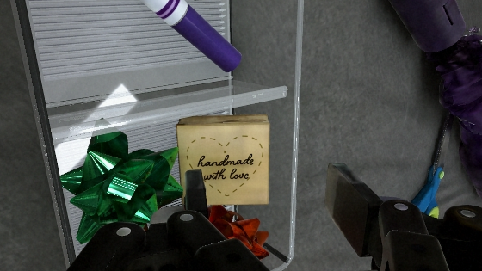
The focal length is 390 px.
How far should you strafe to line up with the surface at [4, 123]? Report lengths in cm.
11.7 centimetres to the left.
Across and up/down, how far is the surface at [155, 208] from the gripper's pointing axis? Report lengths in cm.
5.1 centimetres to the left and 2.7 centimetres down.
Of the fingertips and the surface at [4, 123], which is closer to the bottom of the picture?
The fingertips.
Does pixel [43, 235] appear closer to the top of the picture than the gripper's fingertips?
No.
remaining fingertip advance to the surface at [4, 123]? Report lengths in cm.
3.0 centimetres.
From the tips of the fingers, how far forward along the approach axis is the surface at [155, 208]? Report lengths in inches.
1.2 inches.
